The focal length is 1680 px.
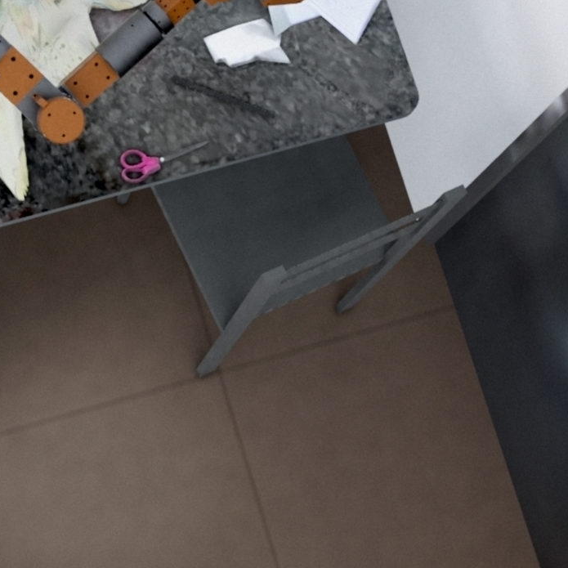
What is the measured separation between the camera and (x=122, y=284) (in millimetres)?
3475

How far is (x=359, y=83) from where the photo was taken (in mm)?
2841

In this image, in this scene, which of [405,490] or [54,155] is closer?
[54,155]

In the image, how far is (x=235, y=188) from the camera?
3.08 m

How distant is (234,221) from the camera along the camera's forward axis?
3.06 meters

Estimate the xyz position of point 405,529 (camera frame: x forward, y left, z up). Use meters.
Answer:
(3.463, -0.251, -0.505)

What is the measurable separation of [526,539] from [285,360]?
62.6 centimetres

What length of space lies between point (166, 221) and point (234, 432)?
0.46 meters

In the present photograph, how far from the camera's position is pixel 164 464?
341.0cm

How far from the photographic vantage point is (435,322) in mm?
3569

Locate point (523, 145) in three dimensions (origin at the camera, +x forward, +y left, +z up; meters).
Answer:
(2.931, -0.419, 0.241)

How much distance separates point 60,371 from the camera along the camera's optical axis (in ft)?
11.21

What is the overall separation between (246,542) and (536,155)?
102.4cm

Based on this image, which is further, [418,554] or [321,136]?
[418,554]

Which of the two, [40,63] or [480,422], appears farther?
[480,422]

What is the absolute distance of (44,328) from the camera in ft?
11.25

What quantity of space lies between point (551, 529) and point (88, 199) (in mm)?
1239
